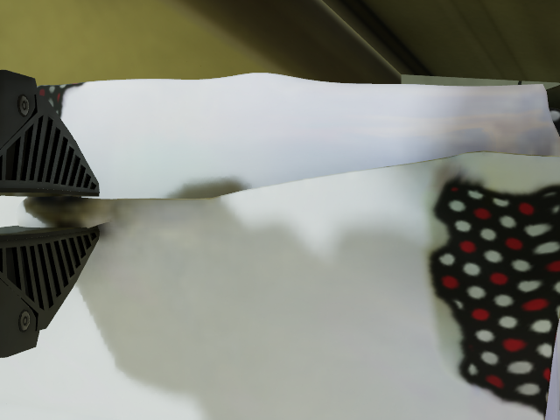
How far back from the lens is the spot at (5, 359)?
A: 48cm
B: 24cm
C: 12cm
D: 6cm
B: 24cm
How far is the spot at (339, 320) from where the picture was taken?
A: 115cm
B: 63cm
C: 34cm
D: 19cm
D: 19cm
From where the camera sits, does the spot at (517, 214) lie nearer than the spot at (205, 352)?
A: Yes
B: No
A: Yes
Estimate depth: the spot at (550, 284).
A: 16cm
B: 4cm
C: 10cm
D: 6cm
A: 16cm
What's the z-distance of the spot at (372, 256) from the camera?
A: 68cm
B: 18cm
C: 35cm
B: 18cm
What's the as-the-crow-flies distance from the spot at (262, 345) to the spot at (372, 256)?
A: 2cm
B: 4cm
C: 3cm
B: 4cm
